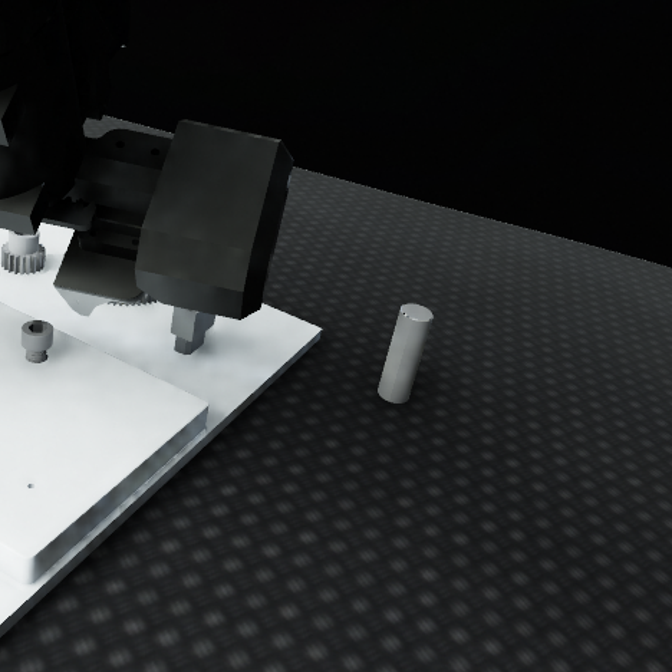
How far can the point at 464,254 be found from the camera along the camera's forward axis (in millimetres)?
586

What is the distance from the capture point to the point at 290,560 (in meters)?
0.307

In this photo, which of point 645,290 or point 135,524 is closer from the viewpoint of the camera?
point 135,524

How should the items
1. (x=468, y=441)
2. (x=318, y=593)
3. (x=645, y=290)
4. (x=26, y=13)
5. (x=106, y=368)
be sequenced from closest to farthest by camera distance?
(x=26, y=13) < (x=318, y=593) < (x=106, y=368) < (x=468, y=441) < (x=645, y=290)

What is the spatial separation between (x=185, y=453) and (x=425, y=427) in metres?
0.122

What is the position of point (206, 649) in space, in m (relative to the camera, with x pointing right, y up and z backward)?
(-0.042, -0.100, -0.268)

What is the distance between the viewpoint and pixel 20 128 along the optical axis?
0.210m

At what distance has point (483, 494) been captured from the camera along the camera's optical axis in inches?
14.27

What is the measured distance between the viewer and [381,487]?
35.2 centimetres

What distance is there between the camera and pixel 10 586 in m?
0.264

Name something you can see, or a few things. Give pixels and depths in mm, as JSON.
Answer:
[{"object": "grey peg", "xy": [402, 341], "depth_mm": 389}, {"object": "small grey gear", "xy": [22, 252], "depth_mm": 419}]

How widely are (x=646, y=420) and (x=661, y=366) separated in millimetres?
69

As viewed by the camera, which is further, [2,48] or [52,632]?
[52,632]

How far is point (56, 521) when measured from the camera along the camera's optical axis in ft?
0.893

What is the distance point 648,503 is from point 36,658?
26.9 cm

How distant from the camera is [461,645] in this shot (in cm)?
29.2

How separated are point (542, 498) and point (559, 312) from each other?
0.198 meters

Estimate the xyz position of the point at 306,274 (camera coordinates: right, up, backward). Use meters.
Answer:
(-0.018, 0.039, -0.507)
